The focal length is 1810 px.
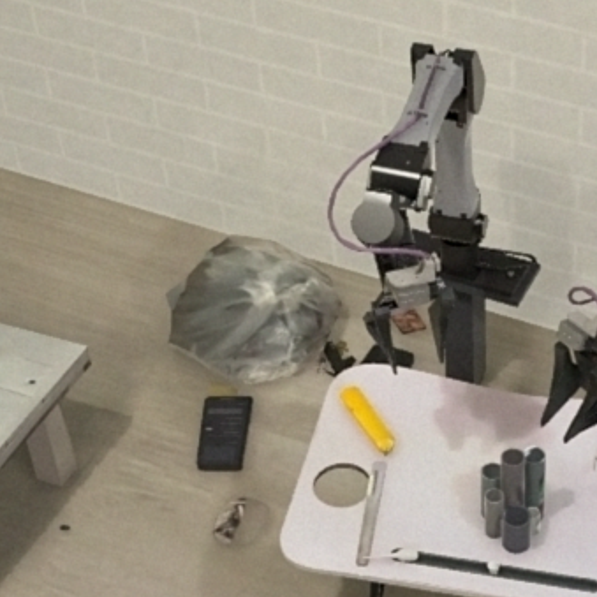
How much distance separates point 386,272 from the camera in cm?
237.3

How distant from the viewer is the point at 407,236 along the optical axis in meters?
2.381

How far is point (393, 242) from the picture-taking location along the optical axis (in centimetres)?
234.2

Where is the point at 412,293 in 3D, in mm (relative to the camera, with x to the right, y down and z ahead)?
(144, -7, 2278)

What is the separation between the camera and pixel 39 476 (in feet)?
9.777

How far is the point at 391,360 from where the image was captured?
239.3 centimetres

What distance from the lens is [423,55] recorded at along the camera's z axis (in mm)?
2518

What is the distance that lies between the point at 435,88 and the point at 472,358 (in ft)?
2.111

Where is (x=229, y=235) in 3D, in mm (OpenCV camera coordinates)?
(-125, -116, 3335)

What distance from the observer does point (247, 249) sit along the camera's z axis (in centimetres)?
325.6

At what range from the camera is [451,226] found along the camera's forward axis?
275.9cm

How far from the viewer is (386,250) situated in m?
2.259

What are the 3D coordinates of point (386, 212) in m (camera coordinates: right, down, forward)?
(0.112, -0.110, 2.306)

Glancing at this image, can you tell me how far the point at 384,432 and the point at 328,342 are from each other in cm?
53.3
